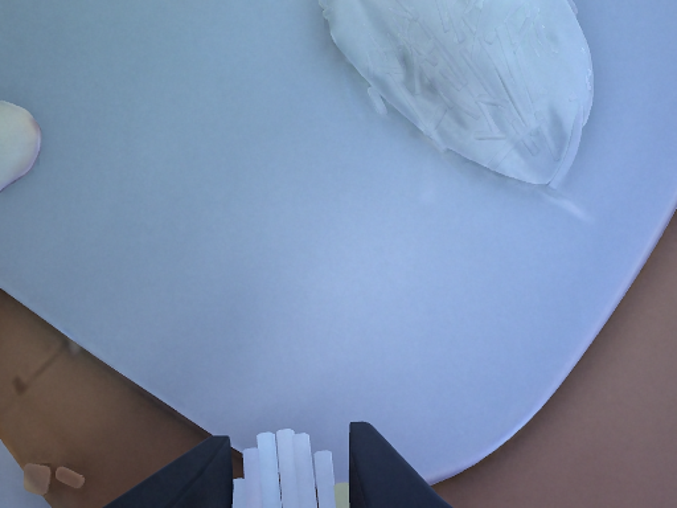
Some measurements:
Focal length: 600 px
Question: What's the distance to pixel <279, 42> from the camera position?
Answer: 17.1 centimetres, roughly.

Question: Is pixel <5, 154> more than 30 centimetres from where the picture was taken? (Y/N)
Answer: N

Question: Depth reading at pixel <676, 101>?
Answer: 15.4 centimetres from the camera.

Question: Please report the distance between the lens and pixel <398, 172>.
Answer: Around 15.2 centimetres.

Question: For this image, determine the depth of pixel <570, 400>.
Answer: Looks like 13.3 centimetres.

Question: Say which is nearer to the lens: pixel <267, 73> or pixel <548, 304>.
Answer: The closer one is pixel <548, 304>.

